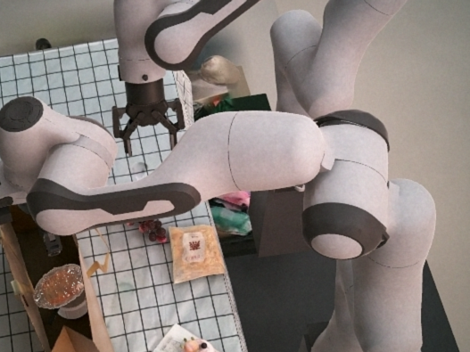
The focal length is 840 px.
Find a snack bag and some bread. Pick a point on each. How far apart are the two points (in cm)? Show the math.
Snack bag: at (193, 257), depth ≈ 179.5 cm
Bread: at (54, 288), depth ≈ 166.0 cm
Difference in the image plane ≈ 28.0 cm
Depth difference = 179.5 − 166.0 = 13.5 cm
Total distance = √(difference in the image plane² + depth difference²) = √(28.0² + 13.5²) = 31.1 cm
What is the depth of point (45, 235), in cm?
136.6
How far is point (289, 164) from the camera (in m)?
1.078
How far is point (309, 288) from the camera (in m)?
2.393
